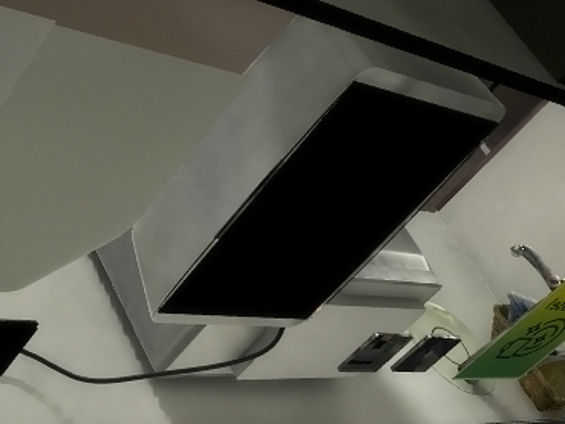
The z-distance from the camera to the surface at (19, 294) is 4.8 ft.
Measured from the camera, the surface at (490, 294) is 8.0 ft away.
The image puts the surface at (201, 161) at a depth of 3.7 ft.
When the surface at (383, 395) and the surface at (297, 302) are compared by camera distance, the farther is the surface at (383, 395).
